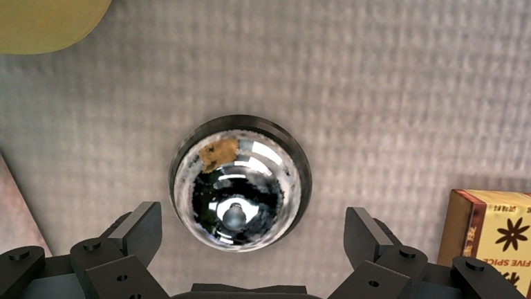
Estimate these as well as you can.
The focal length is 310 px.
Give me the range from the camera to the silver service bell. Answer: 5.9 inches
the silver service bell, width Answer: 2.9 inches
